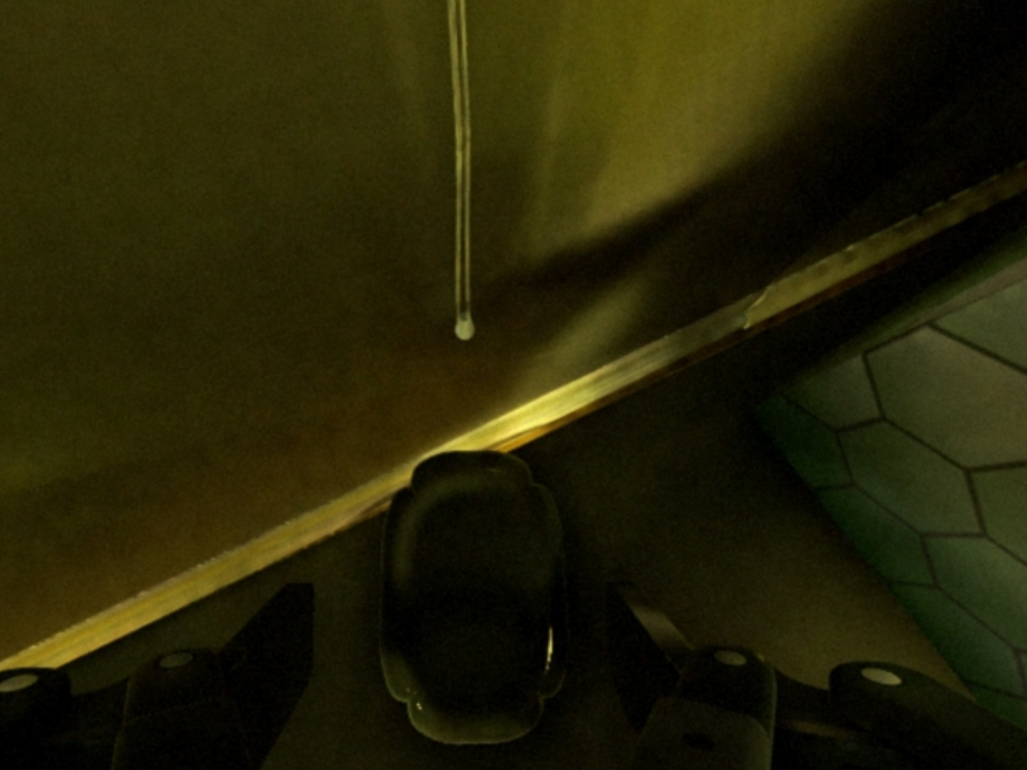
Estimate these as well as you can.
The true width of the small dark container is 4 cm.
